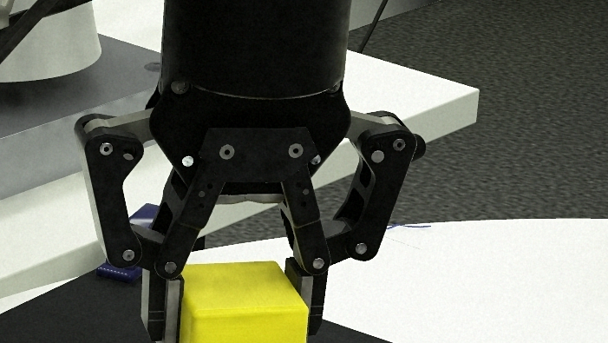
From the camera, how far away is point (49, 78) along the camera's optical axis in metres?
1.431

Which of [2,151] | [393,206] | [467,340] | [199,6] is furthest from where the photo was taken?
[2,151]

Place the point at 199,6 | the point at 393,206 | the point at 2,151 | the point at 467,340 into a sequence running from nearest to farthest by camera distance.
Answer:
the point at 199,6, the point at 393,206, the point at 467,340, the point at 2,151

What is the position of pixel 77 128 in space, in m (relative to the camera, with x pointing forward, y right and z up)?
(0.929, -0.091, 0.017)

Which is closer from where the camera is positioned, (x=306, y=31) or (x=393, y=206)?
(x=306, y=31)

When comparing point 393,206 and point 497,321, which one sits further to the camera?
point 497,321

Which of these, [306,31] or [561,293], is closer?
[306,31]

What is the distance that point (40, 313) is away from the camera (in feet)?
3.921

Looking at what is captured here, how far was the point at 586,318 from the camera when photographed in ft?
4.088

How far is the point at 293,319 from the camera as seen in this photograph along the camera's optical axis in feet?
3.112

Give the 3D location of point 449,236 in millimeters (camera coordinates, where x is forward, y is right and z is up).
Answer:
(1342, 85, -38)

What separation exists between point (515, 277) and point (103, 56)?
33.9cm

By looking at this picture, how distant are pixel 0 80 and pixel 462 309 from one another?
313 millimetres

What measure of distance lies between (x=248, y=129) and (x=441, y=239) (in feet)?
1.410

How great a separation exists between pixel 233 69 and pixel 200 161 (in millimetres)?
51

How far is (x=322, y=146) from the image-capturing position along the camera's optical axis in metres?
0.943

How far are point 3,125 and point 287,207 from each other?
17.11 inches

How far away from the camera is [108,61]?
1472mm

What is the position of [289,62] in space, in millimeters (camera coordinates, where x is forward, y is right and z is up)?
(897, -6, 42)

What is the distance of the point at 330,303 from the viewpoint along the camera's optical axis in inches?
48.80

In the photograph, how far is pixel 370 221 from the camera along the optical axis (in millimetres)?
958

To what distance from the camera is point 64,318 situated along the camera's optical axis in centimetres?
119.2

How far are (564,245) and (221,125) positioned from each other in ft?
1.503
